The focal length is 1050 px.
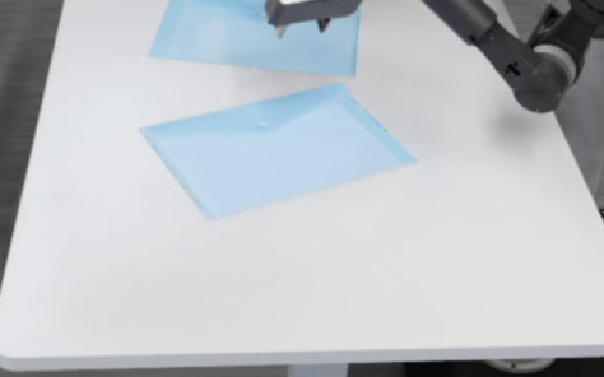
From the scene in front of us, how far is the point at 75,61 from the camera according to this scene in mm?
1735

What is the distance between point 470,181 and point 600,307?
11.74 inches

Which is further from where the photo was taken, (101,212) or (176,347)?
(101,212)

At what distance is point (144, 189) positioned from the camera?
1472 mm

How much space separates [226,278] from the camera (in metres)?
1.331

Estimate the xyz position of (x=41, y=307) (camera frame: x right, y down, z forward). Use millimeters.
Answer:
(-308, 142, 1274)

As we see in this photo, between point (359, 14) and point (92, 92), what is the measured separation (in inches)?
20.78

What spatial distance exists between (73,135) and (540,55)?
68.4cm

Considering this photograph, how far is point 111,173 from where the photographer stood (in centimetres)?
149.7

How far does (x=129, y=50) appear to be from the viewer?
69.85 inches

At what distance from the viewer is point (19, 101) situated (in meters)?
3.039

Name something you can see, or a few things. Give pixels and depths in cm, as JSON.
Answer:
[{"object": "light blue document pouch", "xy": [224, 176], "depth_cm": 150.2}]

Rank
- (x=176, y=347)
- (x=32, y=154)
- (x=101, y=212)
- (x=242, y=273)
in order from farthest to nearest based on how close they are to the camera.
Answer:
(x=32, y=154), (x=101, y=212), (x=242, y=273), (x=176, y=347)

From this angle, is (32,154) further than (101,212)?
Yes

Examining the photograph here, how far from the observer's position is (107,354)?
3.991 feet

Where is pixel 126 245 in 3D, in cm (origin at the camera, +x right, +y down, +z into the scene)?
(-22.4, 7.4, 137.4)

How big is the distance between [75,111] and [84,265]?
1.170 feet

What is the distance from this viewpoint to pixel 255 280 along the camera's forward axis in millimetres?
1330
